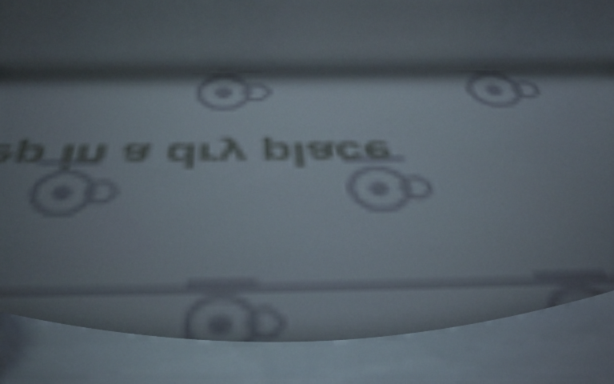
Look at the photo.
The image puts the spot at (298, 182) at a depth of 7.8 cm.
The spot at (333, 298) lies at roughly 6.8 cm from the camera.
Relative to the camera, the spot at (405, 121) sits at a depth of 8.6 cm.
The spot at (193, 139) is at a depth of 8.3 cm.
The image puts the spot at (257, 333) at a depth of 6.5 cm.
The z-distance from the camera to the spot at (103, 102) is 8.7 cm.
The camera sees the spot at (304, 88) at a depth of 9.0 cm.
